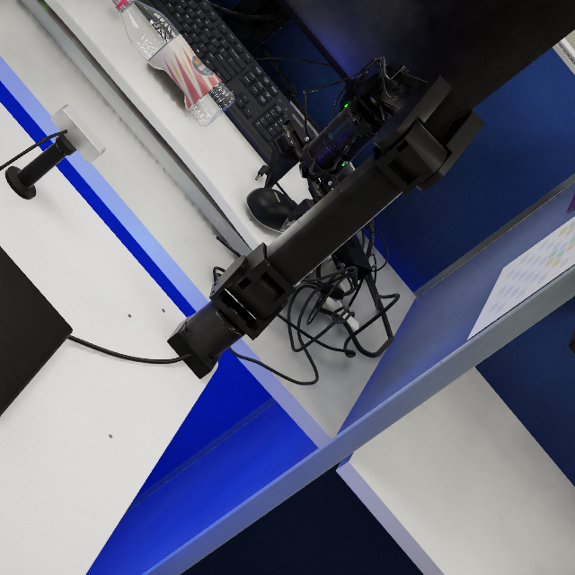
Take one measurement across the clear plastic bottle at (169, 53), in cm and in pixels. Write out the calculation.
Actual size: about 5.9 cm
Opposite edges: (154, 67), (185, 40)
Apparent size = sqrt((185 - 154)^2 + (67 - 40)^2) = 41 px
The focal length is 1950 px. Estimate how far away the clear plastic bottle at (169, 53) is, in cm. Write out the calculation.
Distance = focal length * actual size / apparent size = 1950 * 5.9 / 41 = 280.6 cm
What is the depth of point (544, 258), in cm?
266.8
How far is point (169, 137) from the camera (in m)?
2.71
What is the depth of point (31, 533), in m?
1.99
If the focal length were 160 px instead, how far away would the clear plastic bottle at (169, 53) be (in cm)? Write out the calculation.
Distance = focal length * actual size / apparent size = 160 * 5.9 / 41 = 23.0 cm
